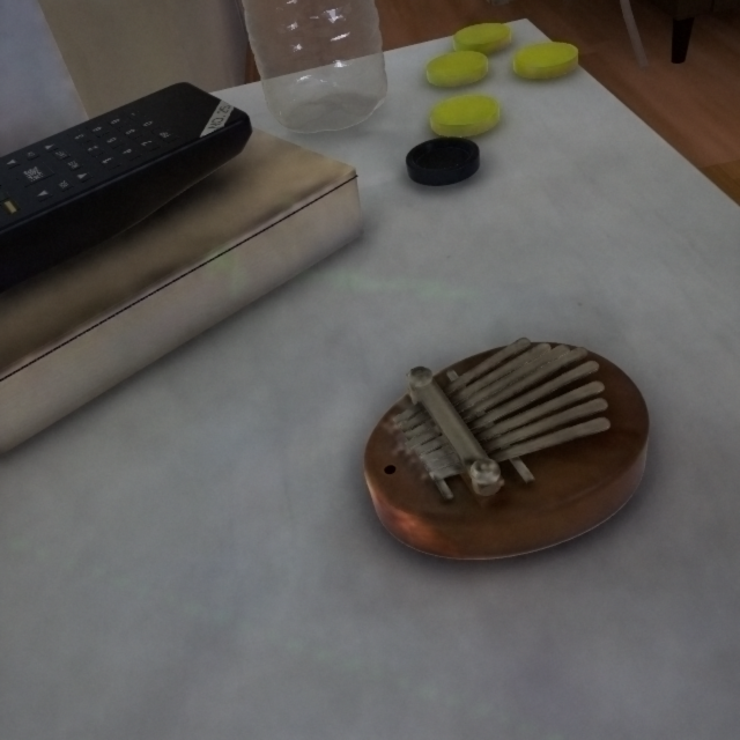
I want to know how far the spot at pixel (109, 86) is from the brown kalimba seen at (460, 441). [m]
Answer: 0.821 m
I want to know how far the black remote seen at (98, 200) is from the yellow chip seen at (467, 112). [m]
Answer: 0.177 m
I want to know how far the spot at pixel (446, 289) is from the spot at pixel (132, 364). [m]
Answer: 0.110 m
I want to know how far the spot at pixel (442, 479) is from the spot at pixel (535, 642). [m]
Answer: 0.039 m
I want to know how far the spot at pixel (226, 256) is from the spot at pixel (624, 206). [m]
Answer: 0.147 m
Camera distance of the spot at pixel (624, 206) in m?
Answer: 0.261 m
what depth is the spot at pixel (535, 642) at
[m]
Answer: 0.150 m
